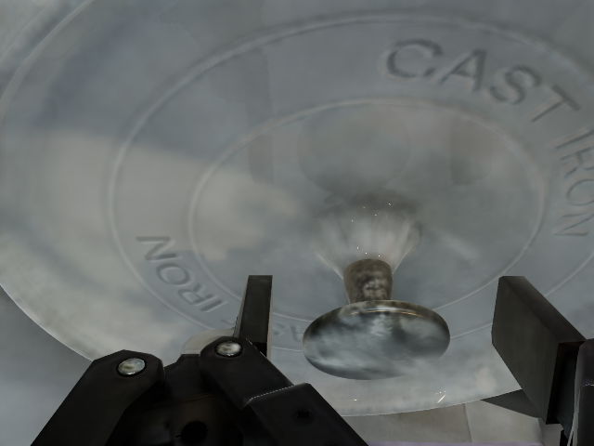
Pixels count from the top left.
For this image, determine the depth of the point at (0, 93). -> About 11.9 centimetres.
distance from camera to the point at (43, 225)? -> About 16.9 centimetres.
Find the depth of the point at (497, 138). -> About 15.0 centimetres.
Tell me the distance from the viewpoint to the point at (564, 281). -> About 20.0 centimetres.
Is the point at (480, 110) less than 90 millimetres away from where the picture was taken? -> Nope.
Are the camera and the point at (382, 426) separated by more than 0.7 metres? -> Nope.
